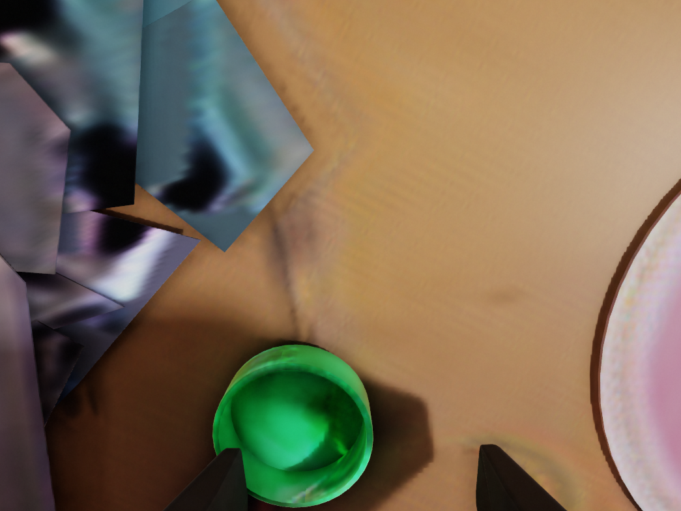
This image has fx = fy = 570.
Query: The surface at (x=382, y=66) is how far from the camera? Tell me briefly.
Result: That's 10.1 centimetres.
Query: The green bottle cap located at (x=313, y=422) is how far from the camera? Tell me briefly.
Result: That's 11.6 centimetres.
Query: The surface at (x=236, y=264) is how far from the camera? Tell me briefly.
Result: That's 11.0 centimetres.
